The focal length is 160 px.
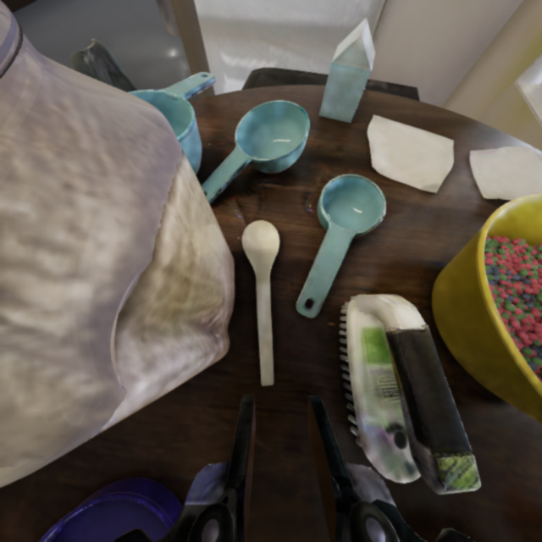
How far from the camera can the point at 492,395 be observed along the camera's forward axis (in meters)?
0.131

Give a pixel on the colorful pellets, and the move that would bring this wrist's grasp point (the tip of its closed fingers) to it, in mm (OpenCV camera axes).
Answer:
[506, 255], offset (188, -88, 45)

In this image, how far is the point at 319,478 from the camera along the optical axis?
0.221 feet

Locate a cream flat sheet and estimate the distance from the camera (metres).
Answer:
[395,141], 0.235 metres

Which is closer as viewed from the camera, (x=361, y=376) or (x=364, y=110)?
(x=361, y=376)

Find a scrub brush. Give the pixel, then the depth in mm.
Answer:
(413, 438), 77 mm

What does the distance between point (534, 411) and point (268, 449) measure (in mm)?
155

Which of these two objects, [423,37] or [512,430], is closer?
[512,430]

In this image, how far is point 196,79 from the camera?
0.610ft

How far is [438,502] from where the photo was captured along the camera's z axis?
109 millimetres

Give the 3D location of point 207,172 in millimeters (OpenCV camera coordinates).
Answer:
(-80, -124, 206)

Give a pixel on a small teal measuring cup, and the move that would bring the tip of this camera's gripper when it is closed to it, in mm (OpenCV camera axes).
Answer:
(349, 206), offset (82, -148, 94)

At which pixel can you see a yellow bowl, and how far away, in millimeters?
(483,351), 100 millimeters

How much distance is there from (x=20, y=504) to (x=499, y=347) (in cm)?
30.0

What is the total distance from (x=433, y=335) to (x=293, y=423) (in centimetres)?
14.1

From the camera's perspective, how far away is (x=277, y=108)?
19.2cm

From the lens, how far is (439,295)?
0.453 ft

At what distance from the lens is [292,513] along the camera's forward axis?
0.345ft

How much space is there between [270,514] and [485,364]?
16.6cm

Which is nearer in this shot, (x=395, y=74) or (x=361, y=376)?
(x=361, y=376)

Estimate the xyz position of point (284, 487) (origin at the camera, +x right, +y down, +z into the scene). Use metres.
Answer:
(0.009, 0.144, 0.109)

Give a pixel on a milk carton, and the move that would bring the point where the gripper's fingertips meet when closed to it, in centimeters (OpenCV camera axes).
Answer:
[346, 100], offset (9.9, -31.2, 13.8)

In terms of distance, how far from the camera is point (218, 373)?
13.1cm
